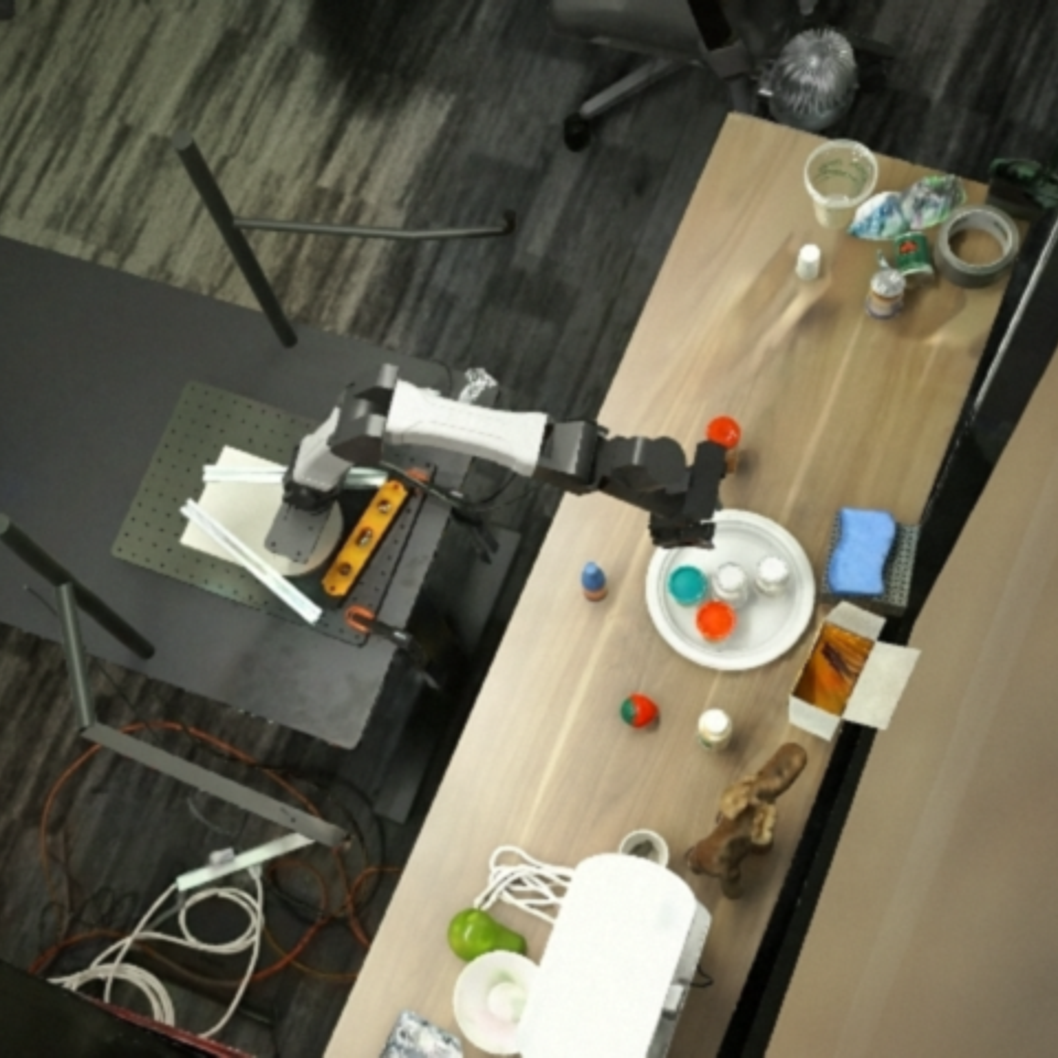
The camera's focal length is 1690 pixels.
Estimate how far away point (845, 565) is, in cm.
215.8
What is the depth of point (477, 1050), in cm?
213.5
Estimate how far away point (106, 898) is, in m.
3.357
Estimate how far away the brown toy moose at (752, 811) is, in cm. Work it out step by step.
True span ≈ 19.1 cm
Opposite edges: (711, 876), (797, 743)
Apparent span = sqrt((797 - 711)^2 + (876 - 743)^2) = 158 px
Depth = focal length * true span / apparent span = 1690 * 19.1 / 158 = 204.3 cm
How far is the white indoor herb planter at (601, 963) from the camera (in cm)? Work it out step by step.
True span ≈ 17.3 cm
Opposite edges: (547, 944), (687, 995)
Apparent span = sqrt((687 - 547)^2 + (995 - 944)^2) = 149 px
Depth = focal length * true span / apparent span = 1690 * 17.3 / 149 = 196.2 cm
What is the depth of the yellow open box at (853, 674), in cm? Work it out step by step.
True span ≈ 16.5 cm
Opposite edges: (826, 738), (879, 617)
Apparent span = sqrt((879 - 826)^2 + (738 - 617)^2) = 132 px
Depth = focal length * true span / apparent span = 1690 * 16.5 / 132 = 211.2 cm
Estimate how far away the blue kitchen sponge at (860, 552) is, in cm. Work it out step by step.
True span ≈ 11.1 cm
Opposite edges: (852, 594), (869, 511)
Apparent span = sqrt((869 - 852)^2 + (594 - 511)^2) = 85 px
Depth = focal length * true span / apparent span = 1690 * 11.1 / 85 = 220.7 cm
